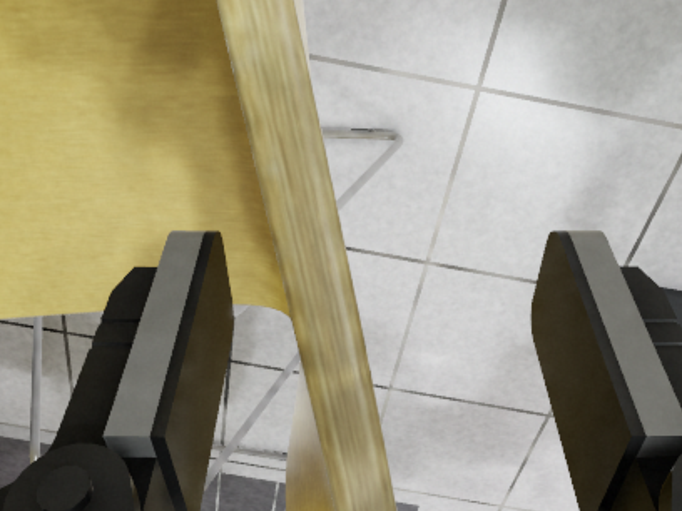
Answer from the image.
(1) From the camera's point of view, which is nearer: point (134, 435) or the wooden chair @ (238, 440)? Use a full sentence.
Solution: Comparing how far point (134, 435) and the wooden chair @ (238, 440) are from the camera, the nearer is point (134, 435).
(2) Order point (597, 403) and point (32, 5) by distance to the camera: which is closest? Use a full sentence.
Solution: Weighing point (597, 403) against point (32, 5) for camera distance, the nearer is point (597, 403).
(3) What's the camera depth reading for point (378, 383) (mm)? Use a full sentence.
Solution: In this image, the depth of point (378, 383) is roughly 1289 mm.
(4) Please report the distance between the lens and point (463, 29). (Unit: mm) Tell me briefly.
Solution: The camera is separated from point (463, 29) by 885 mm.
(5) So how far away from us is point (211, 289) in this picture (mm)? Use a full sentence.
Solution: Seen from the camera, point (211, 289) lies at a depth of 98 mm.
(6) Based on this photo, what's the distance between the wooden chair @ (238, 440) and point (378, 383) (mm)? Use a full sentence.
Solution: The distance of the wooden chair @ (238, 440) from point (378, 383) is about 442 mm.
